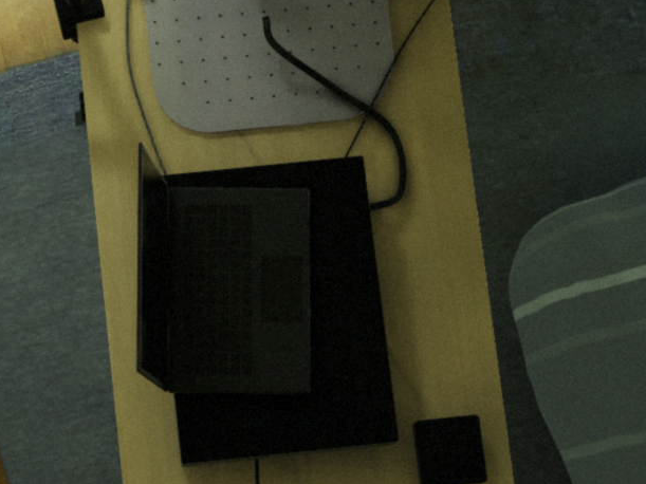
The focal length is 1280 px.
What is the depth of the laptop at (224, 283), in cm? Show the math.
Real span: about 33.8 cm
Opposite edges: (223, 392), (225, 188)
Span in the image = sqrt((225 - 223)^2 + (392 - 188)^2) = 204 px
Depth = focal length * real span / span in the image = 1280 * 33.8 / 204 = 212.1 cm
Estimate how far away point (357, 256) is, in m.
2.101
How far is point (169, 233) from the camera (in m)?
2.085
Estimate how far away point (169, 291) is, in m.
2.073
